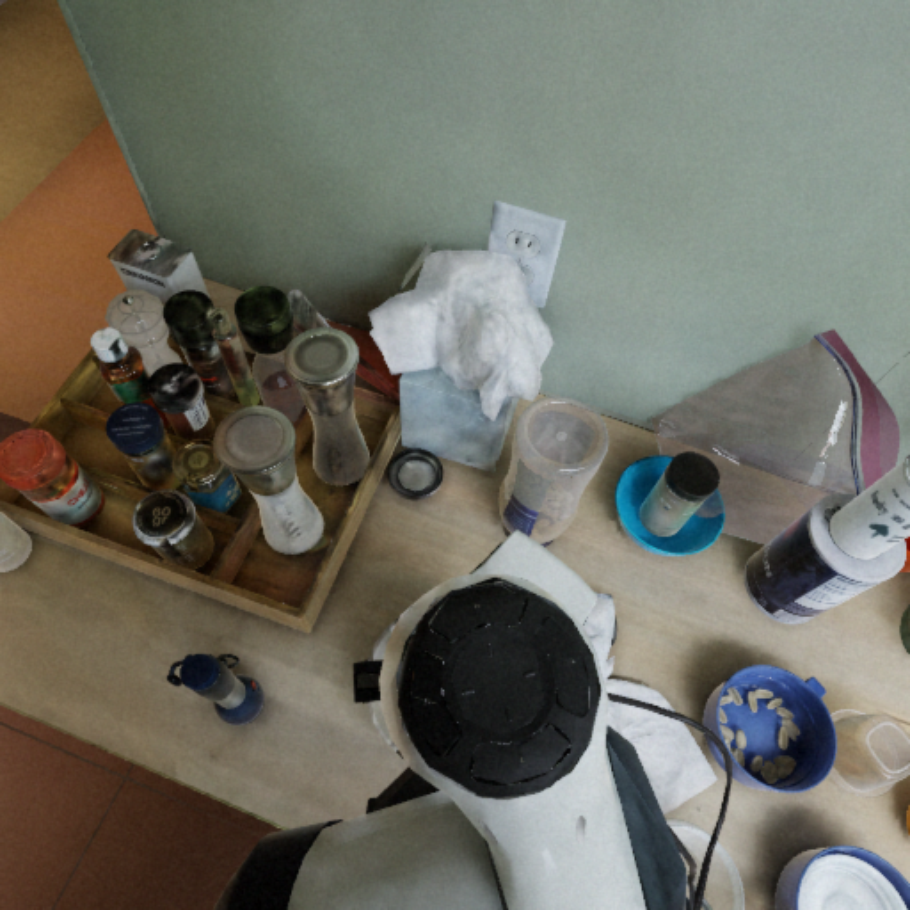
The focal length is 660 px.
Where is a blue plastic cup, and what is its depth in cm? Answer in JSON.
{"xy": [820, 731], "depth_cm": 61.0}
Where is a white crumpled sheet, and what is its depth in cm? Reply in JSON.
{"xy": [448, 324], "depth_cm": 63.9}
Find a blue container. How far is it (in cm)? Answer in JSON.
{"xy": [642, 473], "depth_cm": 75.0}
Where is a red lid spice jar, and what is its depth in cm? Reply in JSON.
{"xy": [75, 493], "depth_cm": 65.0}
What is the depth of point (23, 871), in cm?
129.5
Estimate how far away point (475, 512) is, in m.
0.736
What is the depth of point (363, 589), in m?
0.686
